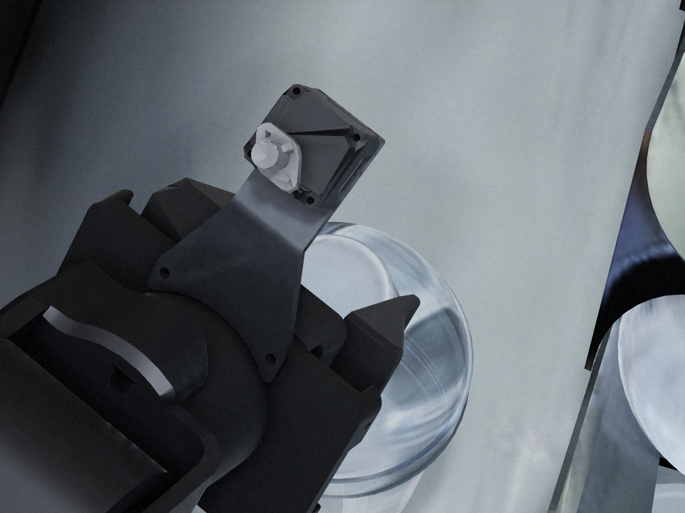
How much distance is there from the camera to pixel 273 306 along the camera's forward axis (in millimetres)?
712

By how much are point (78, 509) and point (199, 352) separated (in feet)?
0.23

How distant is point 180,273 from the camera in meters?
0.72

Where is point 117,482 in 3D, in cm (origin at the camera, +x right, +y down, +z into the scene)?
(-5.7, 5.8, 65.1)

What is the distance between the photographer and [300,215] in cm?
70.2

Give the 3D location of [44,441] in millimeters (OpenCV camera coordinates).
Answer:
(-76, 47, 653)

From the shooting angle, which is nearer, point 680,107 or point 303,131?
point 303,131

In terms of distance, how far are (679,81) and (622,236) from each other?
0.358 ft

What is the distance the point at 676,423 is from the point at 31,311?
237 mm

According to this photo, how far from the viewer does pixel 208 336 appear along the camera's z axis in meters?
0.71

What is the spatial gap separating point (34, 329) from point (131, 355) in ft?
0.10

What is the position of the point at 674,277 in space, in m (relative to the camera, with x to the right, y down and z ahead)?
(0.091, 0.006, 0.699)

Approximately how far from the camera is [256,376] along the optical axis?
2.371ft

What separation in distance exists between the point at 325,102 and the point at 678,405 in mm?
196

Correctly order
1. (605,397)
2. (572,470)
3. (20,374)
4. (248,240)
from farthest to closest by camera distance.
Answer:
(605,397) → (572,470) → (248,240) → (20,374)

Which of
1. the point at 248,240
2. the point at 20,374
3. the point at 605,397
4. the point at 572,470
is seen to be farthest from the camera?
the point at 605,397

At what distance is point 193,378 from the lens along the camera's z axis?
2.266ft

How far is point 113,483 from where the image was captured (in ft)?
2.13

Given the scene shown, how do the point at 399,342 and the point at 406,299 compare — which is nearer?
the point at 399,342

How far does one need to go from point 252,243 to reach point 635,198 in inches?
4.19

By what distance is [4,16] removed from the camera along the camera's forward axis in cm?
101.0

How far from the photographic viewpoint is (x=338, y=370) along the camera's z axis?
2.456 feet

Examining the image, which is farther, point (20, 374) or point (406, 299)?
point (406, 299)
